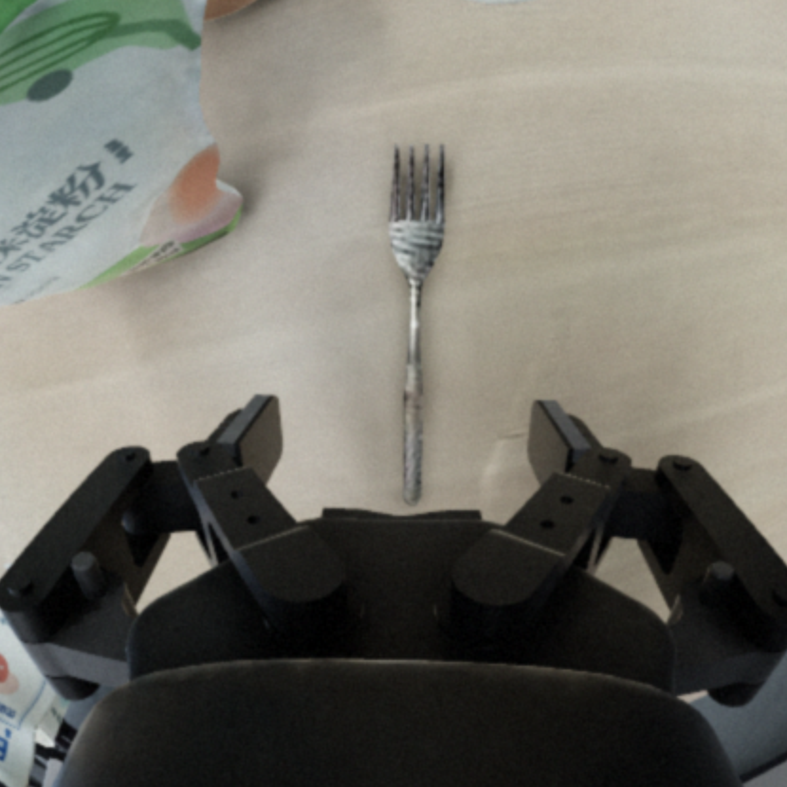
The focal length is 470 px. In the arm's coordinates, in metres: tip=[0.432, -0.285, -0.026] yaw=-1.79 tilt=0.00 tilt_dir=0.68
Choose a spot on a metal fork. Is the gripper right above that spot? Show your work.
Metal fork: at (414, 241)
Spot straight below the gripper: (407, 367)
Error right in the picture ≈ 0.002 m
Error up in the picture ≈ 0.055 m
Picture right, in the arm's axes = (cos(yaw), sin(yaw)) = (cos(-1.79), sin(-1.79)) = (-0.217, -0.976)
Picture up, in the arm's axes = (-sin(yaw), cos(yaw)) = (0.976, -0.217)
Move = error right × picture right + error up × picture up = 0.002 × (-0.217, -0.976) + 0.055 × (0.976, -0.217) = (0.053, -0.014) m
New position = tip + move = (0.432, -0.285) + (0.053, -0.014) = (0.485, -0.299) m
Distance to move = √(0.053² + (-0.014)²) = 0.055 m
Lined up (within 0.02 m)? 0.055 ≥ 0.02, so no
